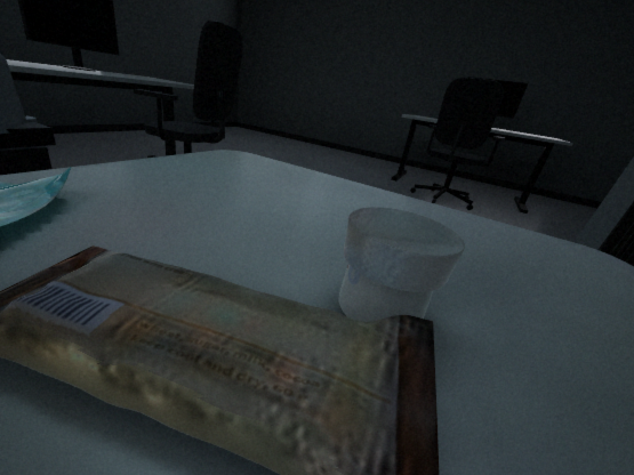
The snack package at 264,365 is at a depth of 9.6 centimeters.
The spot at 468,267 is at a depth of 26.1 centimeters.
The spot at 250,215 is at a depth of 28.8 centimeters.
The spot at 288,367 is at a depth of 9.9 centimeters.
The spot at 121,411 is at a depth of 10.5 centimeters.
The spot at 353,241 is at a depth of 15.5 centimeters.
